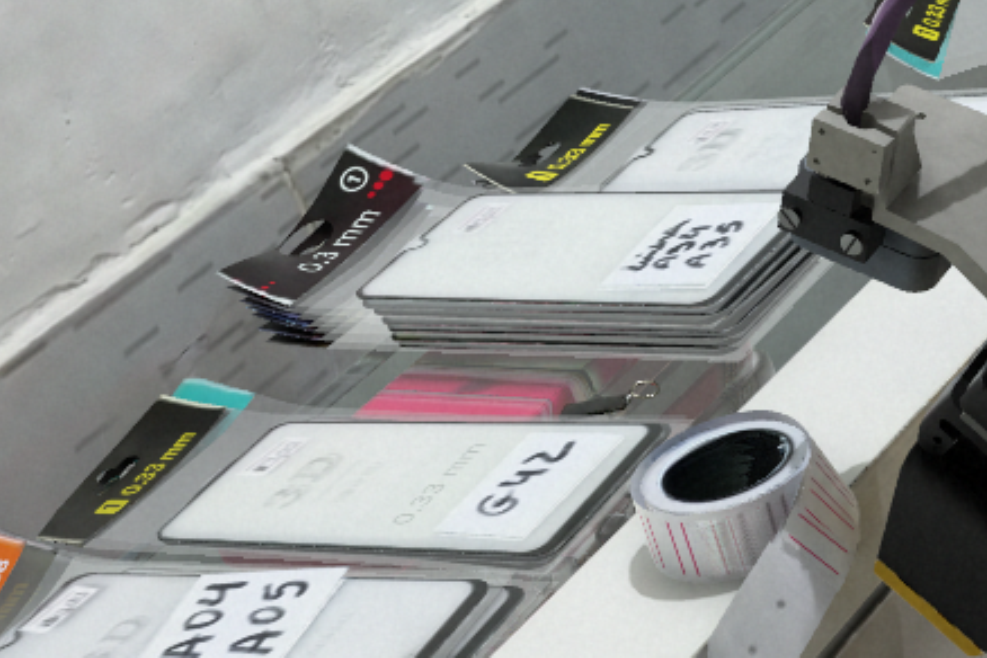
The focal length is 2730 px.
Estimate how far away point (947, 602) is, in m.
0.685
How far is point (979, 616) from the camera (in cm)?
68.1
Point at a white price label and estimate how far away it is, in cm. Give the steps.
Pixel: (828, 555)
Opposite edges: (786, 519), (849, 568)
Apparent size = sqrt((849 - 786)^2 + (568 - 519)^2) = 80 px
Real size: about 2.1 cm
Depth = focal length * real size / apparent size = 2730 * 2.1 / 80 = 71.7 cm
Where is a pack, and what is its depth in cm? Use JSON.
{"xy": [566, 246], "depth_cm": 92.0}
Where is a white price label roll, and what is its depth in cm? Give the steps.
Pixel: (708, 487)
Opposite edges: (628, 490), (858, 504)
Apparent size = sqrt((858 - 628)^2 + (504 - 490)^2) = 230 px
Real size: about 6.2 cm
Depth = focal length * real size / apparent size = 2730 * 6.2 / 230 = 73.6 cm
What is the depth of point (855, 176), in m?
0.657
